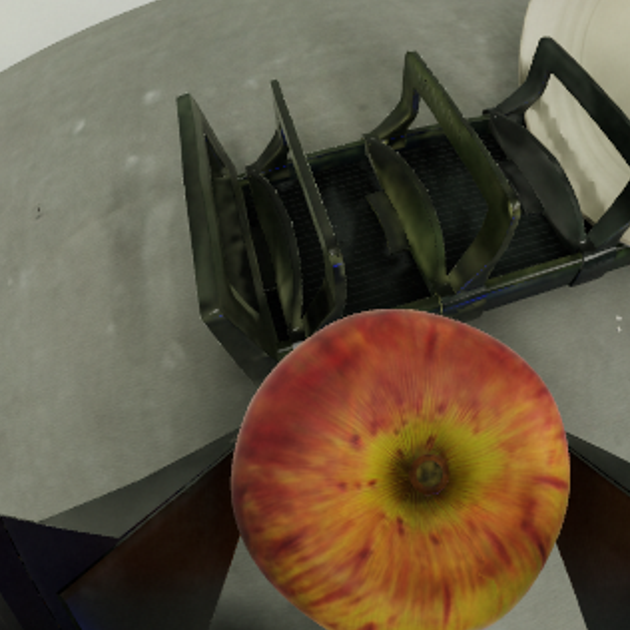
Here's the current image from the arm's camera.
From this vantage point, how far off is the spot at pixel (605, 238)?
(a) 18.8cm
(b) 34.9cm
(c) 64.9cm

(a) 18.8cm

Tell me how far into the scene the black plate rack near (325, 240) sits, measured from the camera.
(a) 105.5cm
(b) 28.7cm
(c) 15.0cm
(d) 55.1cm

(c) 15.0cm

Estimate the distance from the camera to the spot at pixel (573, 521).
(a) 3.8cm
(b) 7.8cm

(b) 7.8cm

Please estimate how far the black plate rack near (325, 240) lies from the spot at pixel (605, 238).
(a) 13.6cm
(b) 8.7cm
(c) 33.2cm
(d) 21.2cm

(a) 13.6cm

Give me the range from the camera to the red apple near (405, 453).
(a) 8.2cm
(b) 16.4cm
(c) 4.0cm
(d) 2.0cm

(a) 8.2cm

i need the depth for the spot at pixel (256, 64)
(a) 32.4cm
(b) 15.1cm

(a) 32.4cm

